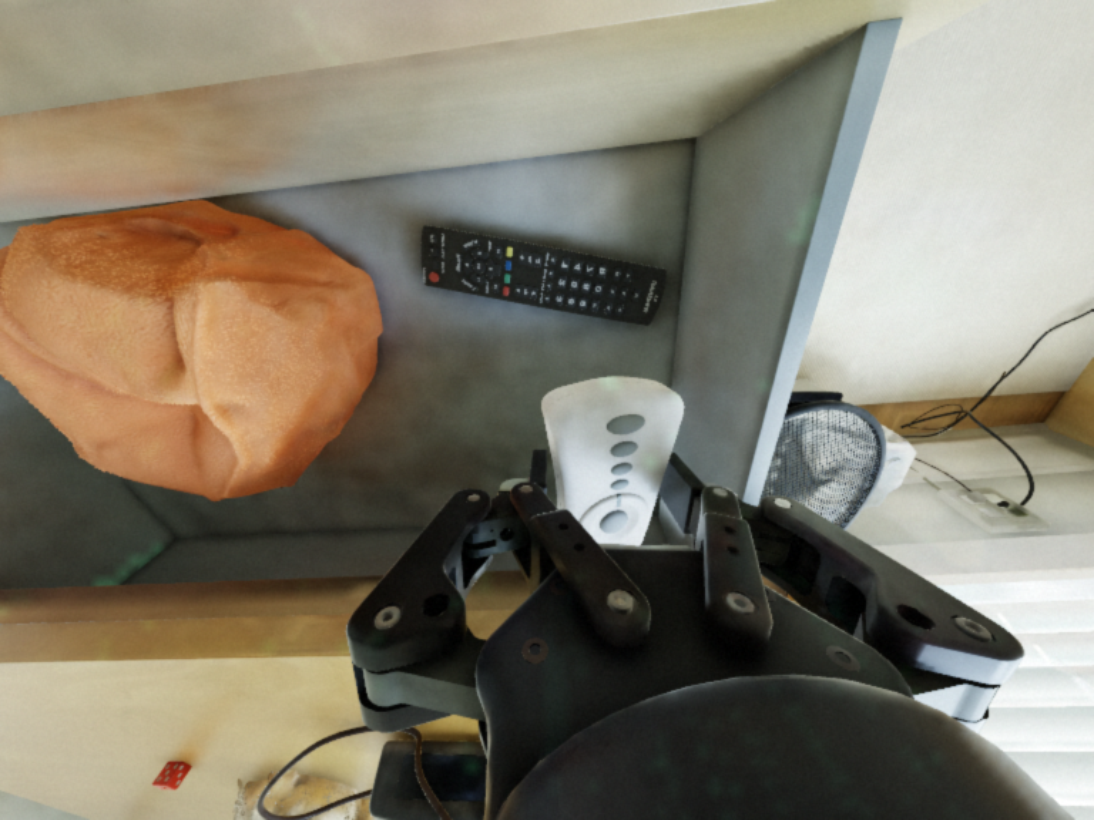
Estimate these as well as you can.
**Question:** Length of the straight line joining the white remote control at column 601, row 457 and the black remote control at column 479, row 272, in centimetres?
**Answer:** 21.3 cm.

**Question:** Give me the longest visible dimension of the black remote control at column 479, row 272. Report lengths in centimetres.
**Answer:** 21.0 cm.

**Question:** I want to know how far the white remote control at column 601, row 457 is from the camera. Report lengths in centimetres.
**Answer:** 13.6 cm.

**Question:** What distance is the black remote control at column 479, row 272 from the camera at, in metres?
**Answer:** 0.277 m.

